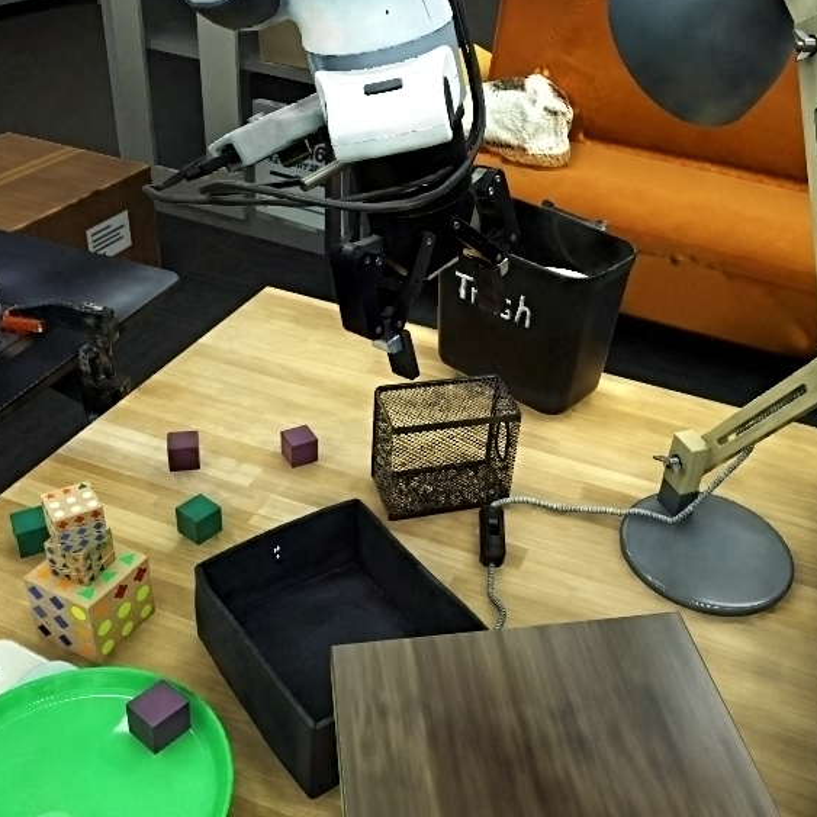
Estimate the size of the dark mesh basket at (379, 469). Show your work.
Actual size ≈ 12.9 cm
Edges: (371, 454), (518, 439)
Apparent size = √((518 − 371)² + (454 − 439)²) = 148 px
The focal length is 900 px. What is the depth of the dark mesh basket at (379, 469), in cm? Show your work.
Distance = focal length × actual size ÷ apparent size = 900 × 12.9 ÷ 148 = 78.4 cm
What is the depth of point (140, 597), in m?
0.63
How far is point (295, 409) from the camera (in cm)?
88.3
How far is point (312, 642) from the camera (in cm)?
63.2
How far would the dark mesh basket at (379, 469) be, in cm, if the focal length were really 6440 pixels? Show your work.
Distance = focal length × actual size ÷ apparent size = 6440 × 12.9 ÷ 148 = 561.3 cm
